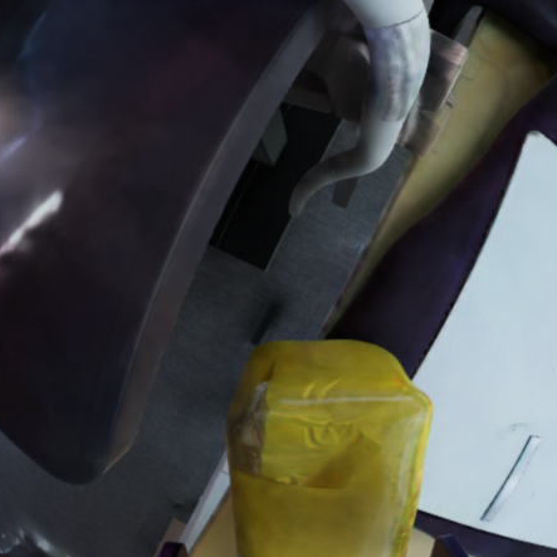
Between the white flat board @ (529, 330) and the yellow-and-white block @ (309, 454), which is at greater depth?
the white flat board
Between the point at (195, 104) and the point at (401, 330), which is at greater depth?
the point at (401, 330)
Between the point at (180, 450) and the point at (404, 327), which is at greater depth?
the point at (180, 450)
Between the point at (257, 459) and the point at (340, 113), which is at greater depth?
the point at (340, 113)
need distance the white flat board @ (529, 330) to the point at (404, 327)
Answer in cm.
6.6 centimeters
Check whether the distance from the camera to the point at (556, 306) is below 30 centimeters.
yes
